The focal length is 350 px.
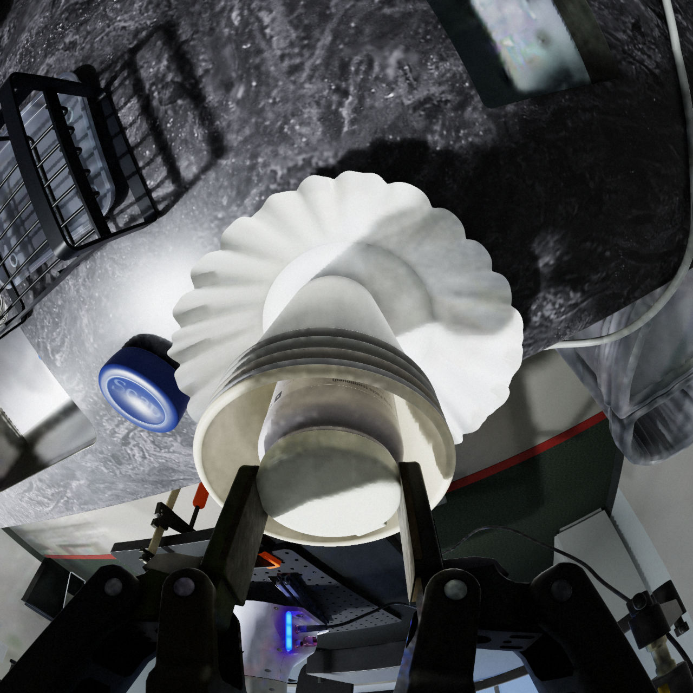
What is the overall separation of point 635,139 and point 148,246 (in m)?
0.356

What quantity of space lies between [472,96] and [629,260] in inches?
6.86

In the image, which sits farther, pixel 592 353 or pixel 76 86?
pixel 592 353

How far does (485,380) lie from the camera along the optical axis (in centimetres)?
19.6

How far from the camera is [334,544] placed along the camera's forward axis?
12.2 cm

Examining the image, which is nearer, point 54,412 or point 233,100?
point 233,100

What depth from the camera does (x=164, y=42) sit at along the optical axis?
5.19 inches

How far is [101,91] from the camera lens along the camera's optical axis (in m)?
0.137

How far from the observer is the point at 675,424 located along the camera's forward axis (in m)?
0.542

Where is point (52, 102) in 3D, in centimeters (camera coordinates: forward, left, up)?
(10.4, 15.9, 13.2)

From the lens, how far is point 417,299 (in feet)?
0.712

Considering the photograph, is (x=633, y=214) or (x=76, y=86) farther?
(x=633, y=214)

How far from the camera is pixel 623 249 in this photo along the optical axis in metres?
0.198

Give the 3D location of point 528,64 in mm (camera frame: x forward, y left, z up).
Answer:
(235, -188, 291)

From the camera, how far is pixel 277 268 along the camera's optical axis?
0.200 meters

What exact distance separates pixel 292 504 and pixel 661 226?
323mm

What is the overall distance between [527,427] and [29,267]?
1654 millimetres
